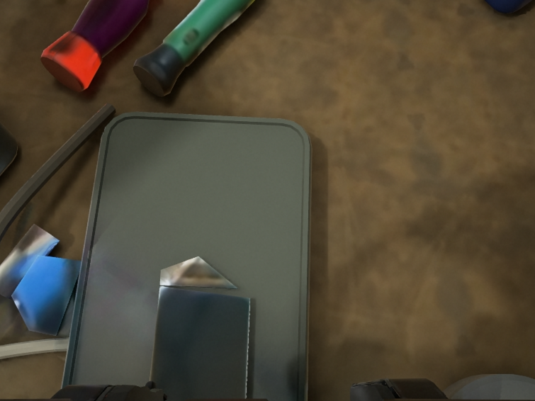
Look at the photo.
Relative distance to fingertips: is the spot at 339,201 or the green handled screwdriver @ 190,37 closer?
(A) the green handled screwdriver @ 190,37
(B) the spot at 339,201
(B)
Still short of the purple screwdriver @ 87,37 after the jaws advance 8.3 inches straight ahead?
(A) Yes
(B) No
(B)
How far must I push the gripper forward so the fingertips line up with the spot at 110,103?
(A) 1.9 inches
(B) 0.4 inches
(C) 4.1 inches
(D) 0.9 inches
(C)
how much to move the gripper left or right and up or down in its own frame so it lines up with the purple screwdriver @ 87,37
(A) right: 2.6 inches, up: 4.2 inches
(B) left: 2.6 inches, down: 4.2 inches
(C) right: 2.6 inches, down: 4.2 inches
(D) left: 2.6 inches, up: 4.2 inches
(D)
